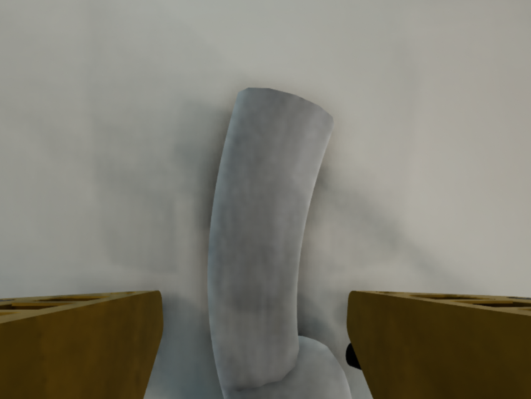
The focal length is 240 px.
how far left-right is the spot at (x=215, y=69) relative to the hand left 0.5 inches
How much should the claw move across and up or down to aim at the spot at (x=198, y=254)? left 0.8 inches, up 0.4 inches
Along the approach direction, how far is the spot at (x=198, y=254) past the fingertips? around 0.8 inches
Given the gripper's current pointing direction, how far ahead of the fingertips is the spot at (x=215, y=69)? around 0.8 inches
